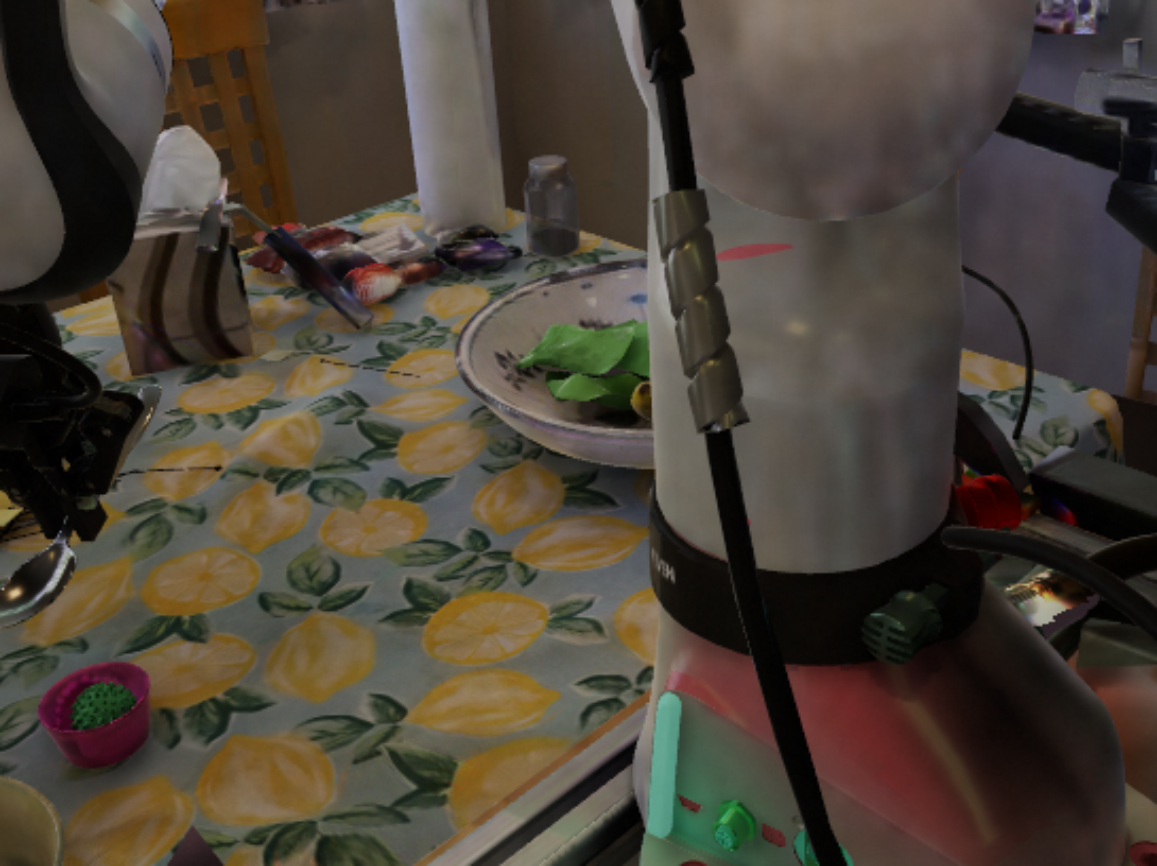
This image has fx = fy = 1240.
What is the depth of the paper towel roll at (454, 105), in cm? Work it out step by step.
Actual span ≈ 9.8 cm
Edge pixels: (408, 110), (496, 101)
Span in pixels = √((496 − 408)² + (110 − 101)²) = 88 px
Distance from the camera = focal length × actual span / span in pixels = 1240 × 9.8 / 88 = 138.1 cm
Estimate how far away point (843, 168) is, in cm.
28.8
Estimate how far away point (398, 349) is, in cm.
117.7
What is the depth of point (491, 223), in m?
1.44
